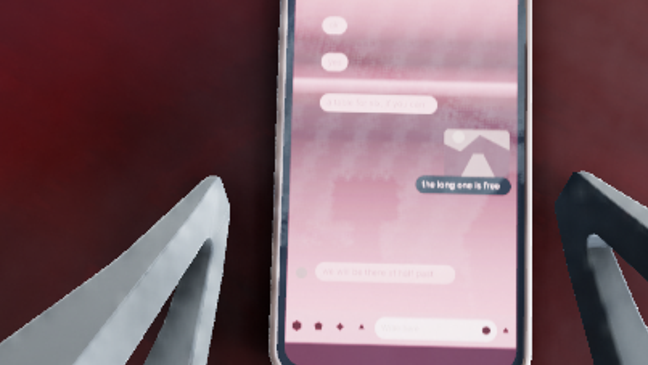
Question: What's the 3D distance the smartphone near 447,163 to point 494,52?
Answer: About 3.6 cm.

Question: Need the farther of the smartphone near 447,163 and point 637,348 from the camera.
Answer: The smartphone near 447,163.

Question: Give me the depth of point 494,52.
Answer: About 11.1 cm.

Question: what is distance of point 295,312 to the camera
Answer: About 11.7 cm.

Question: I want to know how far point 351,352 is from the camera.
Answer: About 11.6 cm.

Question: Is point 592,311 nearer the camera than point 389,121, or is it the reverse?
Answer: Point 592,311.

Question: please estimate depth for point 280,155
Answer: About 11.6 cm.

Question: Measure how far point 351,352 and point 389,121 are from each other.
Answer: About 6.8 cm.

